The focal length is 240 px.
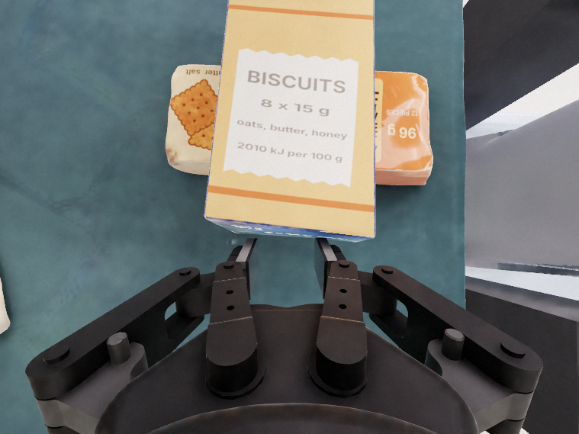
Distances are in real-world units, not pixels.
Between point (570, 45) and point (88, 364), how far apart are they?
60.3 centimetres

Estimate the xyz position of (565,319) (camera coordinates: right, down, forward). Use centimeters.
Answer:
(28.1, 10.4, 24.7)

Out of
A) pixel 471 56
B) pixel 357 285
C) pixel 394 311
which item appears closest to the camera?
pixel 357 285

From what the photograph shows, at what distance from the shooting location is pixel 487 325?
0.07 metres

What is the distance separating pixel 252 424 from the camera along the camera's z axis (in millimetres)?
25

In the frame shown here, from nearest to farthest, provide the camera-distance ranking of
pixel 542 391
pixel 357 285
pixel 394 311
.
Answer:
pixel 357 285 < pixel 394 311 < pixel 542 391

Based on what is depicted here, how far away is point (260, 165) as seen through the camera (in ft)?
0.46

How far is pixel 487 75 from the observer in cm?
41.4

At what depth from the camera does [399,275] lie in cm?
10.5

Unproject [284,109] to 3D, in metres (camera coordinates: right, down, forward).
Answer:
(-0.003, -0.064, 0.144)

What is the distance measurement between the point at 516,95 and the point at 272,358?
65.0 cm

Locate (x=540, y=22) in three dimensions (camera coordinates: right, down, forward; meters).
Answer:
(0.323, -0.251, 0.314)

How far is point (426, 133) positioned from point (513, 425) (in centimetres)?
19.3

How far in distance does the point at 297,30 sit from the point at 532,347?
40.1 centimetres

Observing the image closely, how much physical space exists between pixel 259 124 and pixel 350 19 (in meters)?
0.09

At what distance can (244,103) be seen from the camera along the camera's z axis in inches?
5.67

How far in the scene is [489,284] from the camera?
17.72 inches

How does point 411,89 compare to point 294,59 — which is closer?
point 294,59

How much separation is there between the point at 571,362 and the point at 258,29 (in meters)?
0.40

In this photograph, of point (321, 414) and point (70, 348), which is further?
point (70, 348)

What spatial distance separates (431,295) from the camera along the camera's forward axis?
0.297 ft

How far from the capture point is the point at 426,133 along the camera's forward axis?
202 mm
